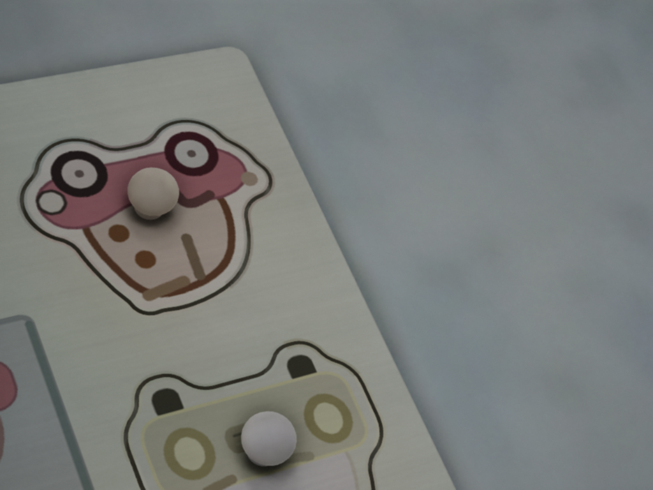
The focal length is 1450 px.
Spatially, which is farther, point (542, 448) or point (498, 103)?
point (498, 103)

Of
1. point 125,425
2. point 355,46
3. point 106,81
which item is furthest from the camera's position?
point 355,46

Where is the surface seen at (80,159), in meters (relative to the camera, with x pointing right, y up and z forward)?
(-0.057, 0.020, 0.333)

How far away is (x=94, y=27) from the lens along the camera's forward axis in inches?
14.29

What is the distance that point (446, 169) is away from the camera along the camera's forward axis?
0.37 meters

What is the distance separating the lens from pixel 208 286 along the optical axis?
32.4 cm

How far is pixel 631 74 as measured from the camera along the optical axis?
1.321ft

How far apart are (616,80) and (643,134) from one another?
0.02m

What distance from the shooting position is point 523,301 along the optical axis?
0.35 m

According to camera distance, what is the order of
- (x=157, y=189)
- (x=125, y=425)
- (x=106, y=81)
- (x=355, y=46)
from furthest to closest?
(x=355, y=46) > (x=106, y=81) > (x=157, y=189) > (x=125, y=425)

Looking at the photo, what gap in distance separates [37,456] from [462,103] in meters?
0.15

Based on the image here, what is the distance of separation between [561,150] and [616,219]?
0.078 feet

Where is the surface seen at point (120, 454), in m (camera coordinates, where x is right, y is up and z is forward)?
(-0.042, -0.043, 0.297)

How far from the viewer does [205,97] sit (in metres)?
0.35

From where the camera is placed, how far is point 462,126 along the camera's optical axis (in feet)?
1.24

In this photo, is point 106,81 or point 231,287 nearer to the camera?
point 231,287

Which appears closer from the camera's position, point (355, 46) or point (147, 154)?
point (147, 154)

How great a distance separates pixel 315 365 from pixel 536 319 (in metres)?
0.06

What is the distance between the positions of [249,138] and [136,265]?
47 mm

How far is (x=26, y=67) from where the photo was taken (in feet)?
1.15

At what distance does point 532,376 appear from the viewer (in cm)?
34.0

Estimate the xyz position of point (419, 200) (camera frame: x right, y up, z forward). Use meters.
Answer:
(0.023, 0.011, 0.360)

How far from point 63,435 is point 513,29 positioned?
7.01 inches
